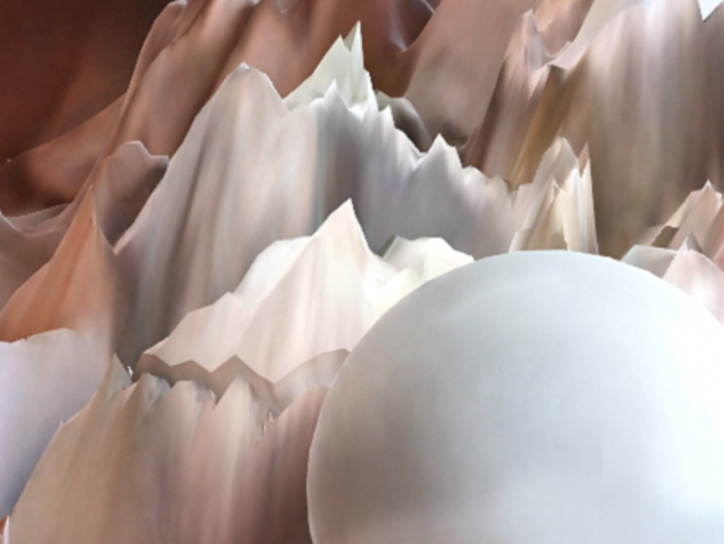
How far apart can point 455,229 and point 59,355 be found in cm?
8.0

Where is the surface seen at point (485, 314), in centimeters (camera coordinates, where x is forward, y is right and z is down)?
(56.5, 1.9, 0.7)

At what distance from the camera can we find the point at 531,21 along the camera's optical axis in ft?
2.394

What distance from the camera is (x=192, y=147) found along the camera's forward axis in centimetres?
71.1

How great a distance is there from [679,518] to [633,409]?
18 millimetres

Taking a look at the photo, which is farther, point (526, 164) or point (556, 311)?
point (526, 164)

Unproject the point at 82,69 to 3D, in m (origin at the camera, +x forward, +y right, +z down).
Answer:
(0.898, -0.069, -0.050)

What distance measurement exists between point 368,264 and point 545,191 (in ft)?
0.141

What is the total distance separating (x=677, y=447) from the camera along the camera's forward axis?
555 mm

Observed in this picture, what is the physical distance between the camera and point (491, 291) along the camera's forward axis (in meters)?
0.569

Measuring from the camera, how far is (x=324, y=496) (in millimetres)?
574

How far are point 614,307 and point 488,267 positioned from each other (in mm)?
24

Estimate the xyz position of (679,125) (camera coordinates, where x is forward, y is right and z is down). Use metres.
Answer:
(0.696, 0.061, -0.028)

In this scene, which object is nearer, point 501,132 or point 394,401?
point 394,401

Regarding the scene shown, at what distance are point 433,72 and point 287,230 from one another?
3.78 inches

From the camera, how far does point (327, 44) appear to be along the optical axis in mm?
800

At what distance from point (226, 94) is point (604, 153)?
0.242 feet

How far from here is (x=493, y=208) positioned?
69.9cm

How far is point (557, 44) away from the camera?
733 mm

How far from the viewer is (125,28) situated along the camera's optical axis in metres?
0.894

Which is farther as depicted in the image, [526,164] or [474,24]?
[474,24]

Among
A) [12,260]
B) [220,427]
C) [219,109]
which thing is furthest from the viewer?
[12,260]

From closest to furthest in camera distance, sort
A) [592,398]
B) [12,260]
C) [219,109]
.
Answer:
[592,398] < [219,109] < [12,260]
